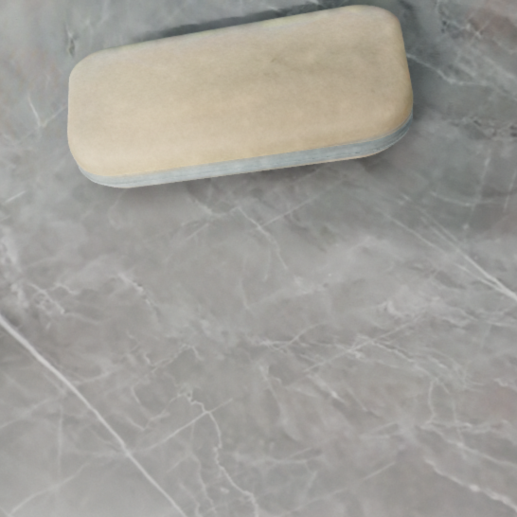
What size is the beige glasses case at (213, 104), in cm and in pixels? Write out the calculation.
True size ≈ 16.5 cm
Opposite edges: (67, 129), (408, 72)
Apparent size = sqrt((408 - 67)^2 + (129 - 72)^2) = 346 px
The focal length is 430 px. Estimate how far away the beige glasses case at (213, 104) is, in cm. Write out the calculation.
Distance from the camera = focal length * true size / apparent size = 430 * 16.5 / 346 = 20.5 cm
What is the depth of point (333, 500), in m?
0.217
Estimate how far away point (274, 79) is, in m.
0.203
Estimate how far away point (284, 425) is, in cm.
22.5
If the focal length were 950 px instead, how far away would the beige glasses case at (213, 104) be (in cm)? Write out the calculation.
Distance from the camera = focal length * true size / apparent size = 950 * 16.5 / 346 = 45.3 cm
